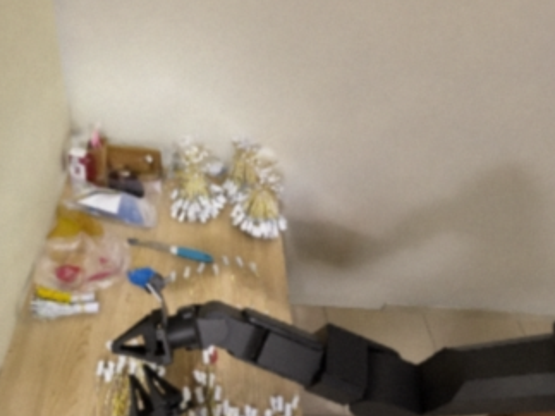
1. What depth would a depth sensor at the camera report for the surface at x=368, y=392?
31.2 inches
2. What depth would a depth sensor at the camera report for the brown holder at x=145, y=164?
48.6 inches
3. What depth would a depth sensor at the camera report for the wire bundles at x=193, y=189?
47.3 inches
